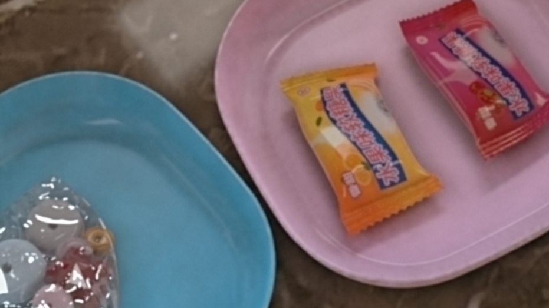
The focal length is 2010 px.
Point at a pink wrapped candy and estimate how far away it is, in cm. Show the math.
Location: (464, 70)
Edges: (442, 93), (510, 47)
Apparent size = sqrt((510 - 442)**2 + (93 - 47)**2) = 82 px
Real size ~ 3.0 cm
Depth = focal length * real size / apparent size = 2010 * 3.0 / 82 = 73.5 cm
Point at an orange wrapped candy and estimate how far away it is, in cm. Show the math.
Location: (377, 157)
Edges: (317, 157), (393, 118)
Apparent size = sqrt((393 - 317)**2 + (157 - 118)**2) = 85 px
Real size ~ 3.0 cm
Depth = focal length * real size / apparent size = 2010 * 3.0 / 85 = 70.9 cm
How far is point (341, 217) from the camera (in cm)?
68.5
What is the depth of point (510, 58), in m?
0.702
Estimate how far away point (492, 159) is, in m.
0.700
